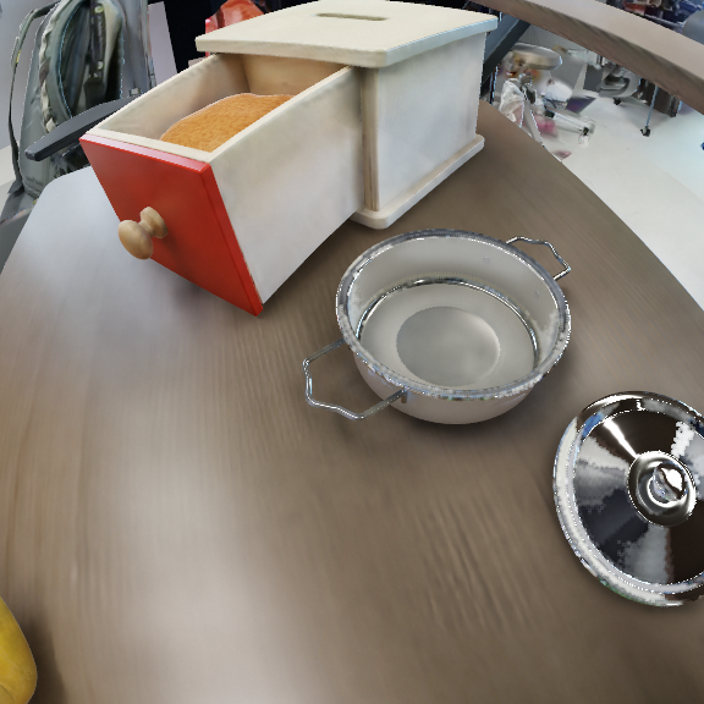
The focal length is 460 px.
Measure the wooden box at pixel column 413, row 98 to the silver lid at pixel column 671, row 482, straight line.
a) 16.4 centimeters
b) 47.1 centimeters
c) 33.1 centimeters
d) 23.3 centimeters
d) 23.3 centimeters

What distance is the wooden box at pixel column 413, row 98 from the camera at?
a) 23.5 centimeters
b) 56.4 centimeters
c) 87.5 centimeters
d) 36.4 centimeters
a) 23.5 centimeters

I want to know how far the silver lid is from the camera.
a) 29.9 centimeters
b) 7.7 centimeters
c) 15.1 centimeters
c) 15.1 centimeters

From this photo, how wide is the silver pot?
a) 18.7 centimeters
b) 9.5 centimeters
b) 9.5 centimeters

